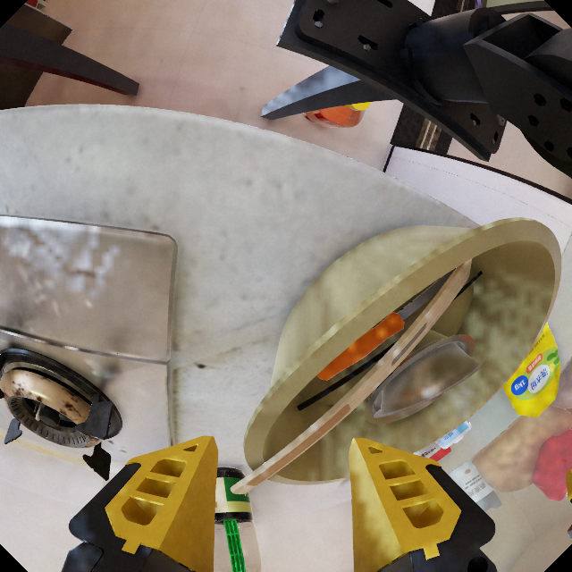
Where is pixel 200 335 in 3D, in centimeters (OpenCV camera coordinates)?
(-7.5, 4.3, 22.1)

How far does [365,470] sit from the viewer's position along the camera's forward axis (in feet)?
0.24

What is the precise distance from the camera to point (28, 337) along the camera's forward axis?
0.17 m

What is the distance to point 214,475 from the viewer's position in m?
0.09

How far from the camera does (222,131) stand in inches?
5.55

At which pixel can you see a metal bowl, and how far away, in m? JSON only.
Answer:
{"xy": [408, 384], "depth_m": 0.227}

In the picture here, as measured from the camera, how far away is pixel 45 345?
6.95 inches

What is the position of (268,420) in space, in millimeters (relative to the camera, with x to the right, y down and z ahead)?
(-10, 76, 137)

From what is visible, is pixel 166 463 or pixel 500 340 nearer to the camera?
pixel 166 463

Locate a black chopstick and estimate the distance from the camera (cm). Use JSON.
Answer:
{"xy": [361, 367], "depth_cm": 26.7}

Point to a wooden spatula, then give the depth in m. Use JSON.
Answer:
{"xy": [321, 429], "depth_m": 0.187}

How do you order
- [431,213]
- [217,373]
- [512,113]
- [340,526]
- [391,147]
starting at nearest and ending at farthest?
[512,113] < [431,213] < [217,373] < [340,526] < [391,147]

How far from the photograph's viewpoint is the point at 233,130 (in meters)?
0.14

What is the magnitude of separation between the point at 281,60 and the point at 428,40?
80.9 centimetres

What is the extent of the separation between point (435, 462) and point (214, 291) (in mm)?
180

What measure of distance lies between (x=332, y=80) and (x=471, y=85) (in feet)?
0.64

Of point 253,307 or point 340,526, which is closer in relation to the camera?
point 253,307

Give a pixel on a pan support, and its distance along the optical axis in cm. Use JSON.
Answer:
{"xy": [98, 418], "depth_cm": 19.1}

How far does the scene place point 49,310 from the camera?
165 millimetres

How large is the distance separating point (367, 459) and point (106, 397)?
10.86 inches

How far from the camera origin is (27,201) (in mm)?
121
